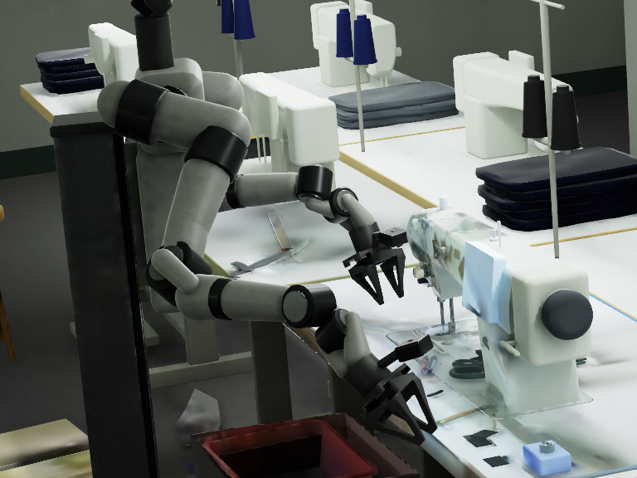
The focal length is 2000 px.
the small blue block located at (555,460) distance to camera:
2.90 meters
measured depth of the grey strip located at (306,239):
4.32 meters
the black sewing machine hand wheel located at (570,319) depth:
3.03 meters
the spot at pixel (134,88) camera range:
3.22 meters
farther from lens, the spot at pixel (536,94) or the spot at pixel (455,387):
the spot at pixel (536,94)
